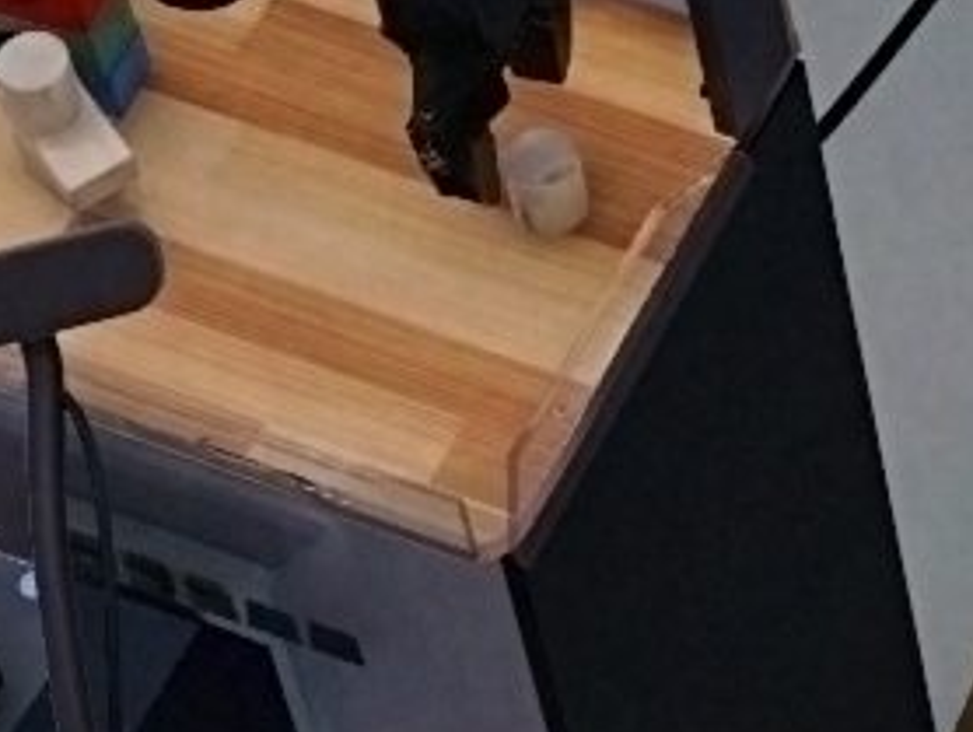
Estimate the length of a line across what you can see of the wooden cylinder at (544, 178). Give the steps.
Physical span ~ 4.0 cm
Edge pixels: (532, 129), (559, 234)
Apparent span = sqrt((559 - 532)**2 + (234 - 129)**2) = 108 px
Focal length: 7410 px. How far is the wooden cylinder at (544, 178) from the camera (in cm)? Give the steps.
Depth = focal length * physical span / apparent span = 7410 * 4.0 / 108 = 274.4 cm
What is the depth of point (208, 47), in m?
2.846
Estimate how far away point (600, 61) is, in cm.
281.1
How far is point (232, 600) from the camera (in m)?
2.827
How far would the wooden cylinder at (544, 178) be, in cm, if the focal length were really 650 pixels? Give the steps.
Depth = focal length * physical span / apparent span = 650 * 4.0 / 108 = 24.1 cm
